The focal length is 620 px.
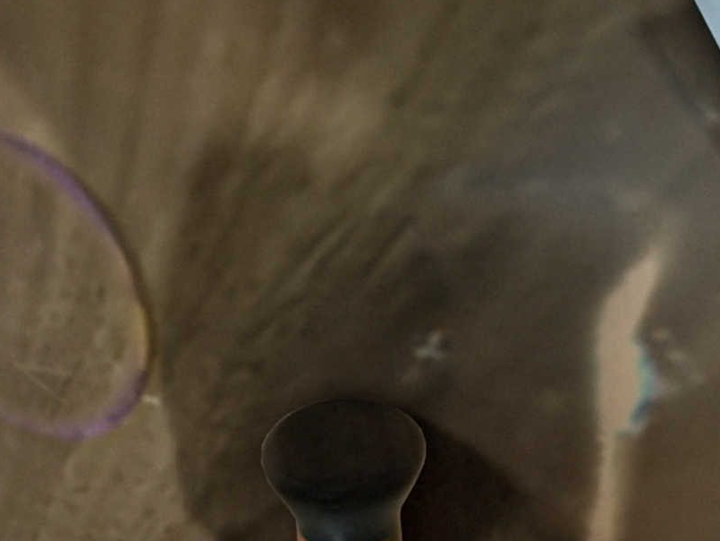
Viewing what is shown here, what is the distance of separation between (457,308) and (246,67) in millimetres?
39

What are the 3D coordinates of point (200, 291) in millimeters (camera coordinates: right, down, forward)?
(-23, 3, 91)

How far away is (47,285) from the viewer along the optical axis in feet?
0.33

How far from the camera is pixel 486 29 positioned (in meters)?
0.07

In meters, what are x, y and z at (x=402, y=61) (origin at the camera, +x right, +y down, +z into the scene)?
(0.005, -0.023, 0.070)

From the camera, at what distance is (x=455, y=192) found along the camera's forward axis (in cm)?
7.2

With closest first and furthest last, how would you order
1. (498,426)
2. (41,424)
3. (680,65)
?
(680,65), (498,426), (41,424)

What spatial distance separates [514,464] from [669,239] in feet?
0.12

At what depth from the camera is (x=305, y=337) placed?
0.09 metres

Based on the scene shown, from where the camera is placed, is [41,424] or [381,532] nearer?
[381,532]

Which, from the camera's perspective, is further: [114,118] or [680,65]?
[114,118]

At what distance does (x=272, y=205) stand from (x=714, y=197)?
0.168 feet

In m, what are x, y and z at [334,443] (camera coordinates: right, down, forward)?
(-0.003, 0.022, 0.076)

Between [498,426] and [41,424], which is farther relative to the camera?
[41,424]

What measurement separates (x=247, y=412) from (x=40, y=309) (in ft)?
0.13

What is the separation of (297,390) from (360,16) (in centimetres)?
5.2

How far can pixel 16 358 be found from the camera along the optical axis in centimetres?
11.1

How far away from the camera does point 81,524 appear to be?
0.403 feet

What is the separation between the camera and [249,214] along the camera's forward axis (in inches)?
3.29

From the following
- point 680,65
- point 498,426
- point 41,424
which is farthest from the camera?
point 41,424

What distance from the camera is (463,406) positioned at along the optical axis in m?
0.08

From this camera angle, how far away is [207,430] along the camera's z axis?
0.330ft
